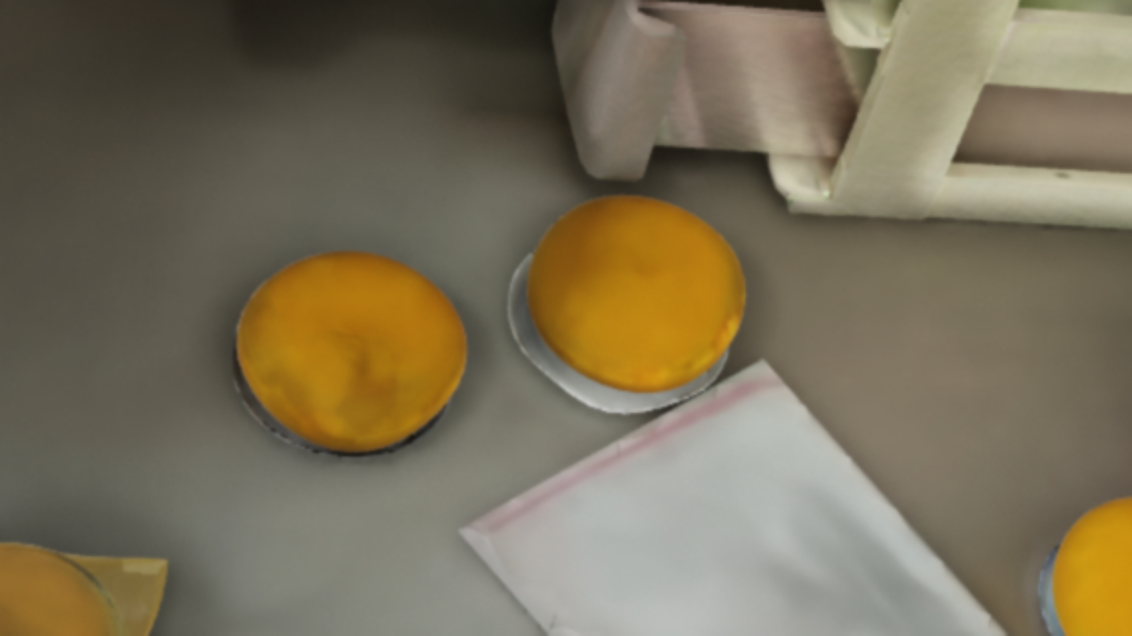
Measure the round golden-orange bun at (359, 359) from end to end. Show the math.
Actual span ≈ 8.5 cm
Opposite edges: (245, 307), (450, 400)
Span in the image = √((450 - 245)² + (400 - 307)²) = 225 px
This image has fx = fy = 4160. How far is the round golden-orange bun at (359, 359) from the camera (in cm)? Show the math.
Depth = focal length × actual span / span in the image = 4160 × 8.5 / 225 = 157.2 cm
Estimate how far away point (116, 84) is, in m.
1.666
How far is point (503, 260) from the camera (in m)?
1.652
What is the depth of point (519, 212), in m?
1.670
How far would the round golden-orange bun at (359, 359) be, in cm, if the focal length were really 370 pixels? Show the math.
Depth = focal length × actual span / span in the image = 370 × 8.5 / 225 = 14.0 cm
